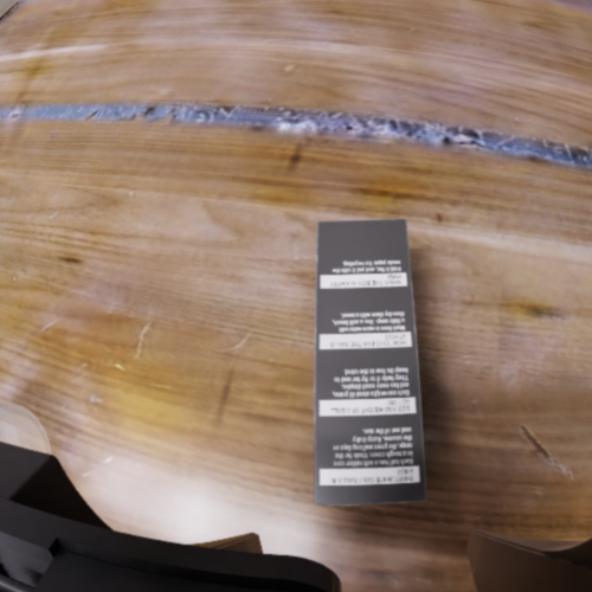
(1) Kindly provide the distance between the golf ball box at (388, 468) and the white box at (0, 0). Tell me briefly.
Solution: Around 77.6 cm.
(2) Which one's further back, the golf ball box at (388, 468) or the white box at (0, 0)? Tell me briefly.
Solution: the white box
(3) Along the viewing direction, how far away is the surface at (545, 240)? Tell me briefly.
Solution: Roughly 23.6 cm from the viewpoint.
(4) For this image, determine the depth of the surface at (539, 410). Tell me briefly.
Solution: The depth is 19.9 cm.
